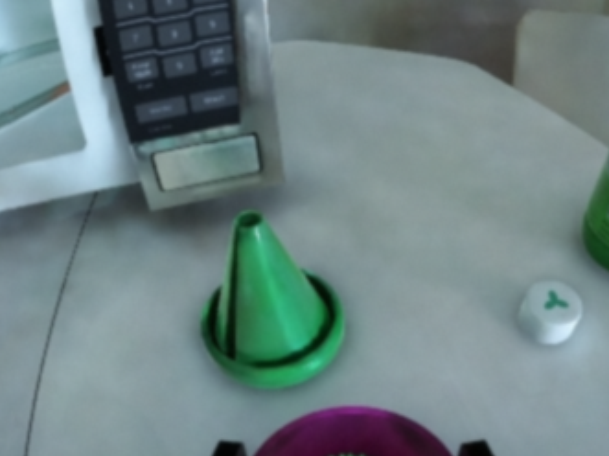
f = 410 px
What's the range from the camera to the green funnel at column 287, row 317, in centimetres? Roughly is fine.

17 cm

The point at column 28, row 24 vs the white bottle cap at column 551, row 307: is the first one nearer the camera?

no

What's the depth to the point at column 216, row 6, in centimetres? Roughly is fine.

19 cm

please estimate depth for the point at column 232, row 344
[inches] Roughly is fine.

7 in

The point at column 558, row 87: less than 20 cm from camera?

no

